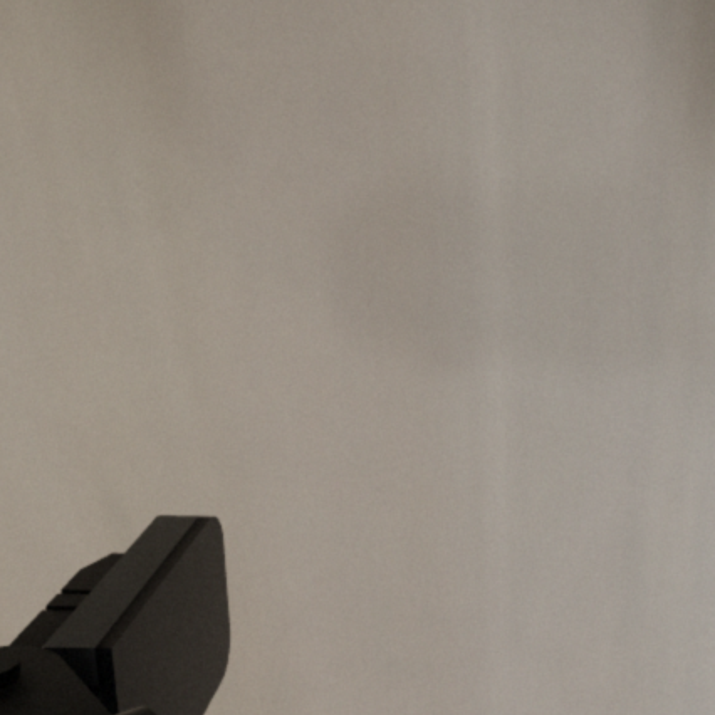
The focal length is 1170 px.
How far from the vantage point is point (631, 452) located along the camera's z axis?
23.4cm

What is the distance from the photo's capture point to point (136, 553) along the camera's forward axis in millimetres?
136

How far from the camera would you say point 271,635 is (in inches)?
11.00

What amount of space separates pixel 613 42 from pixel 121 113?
0.295 feet

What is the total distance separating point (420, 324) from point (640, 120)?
0.059m

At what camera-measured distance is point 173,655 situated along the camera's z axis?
0.131m

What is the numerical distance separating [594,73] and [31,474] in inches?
5.99

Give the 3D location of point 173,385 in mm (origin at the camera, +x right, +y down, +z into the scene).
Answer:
(-37, 6, 251)

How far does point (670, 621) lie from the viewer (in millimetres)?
252

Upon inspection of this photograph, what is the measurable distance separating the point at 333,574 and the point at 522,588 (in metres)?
0.043

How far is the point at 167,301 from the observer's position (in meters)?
0.241

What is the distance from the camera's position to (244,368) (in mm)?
245

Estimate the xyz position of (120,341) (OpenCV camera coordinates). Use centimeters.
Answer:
(-4.7, -0.3, 24.8)

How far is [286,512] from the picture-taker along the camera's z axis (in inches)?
10.26

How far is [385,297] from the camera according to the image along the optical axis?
23.0 centimetres

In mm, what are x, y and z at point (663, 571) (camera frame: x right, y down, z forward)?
(67, 47, 246)
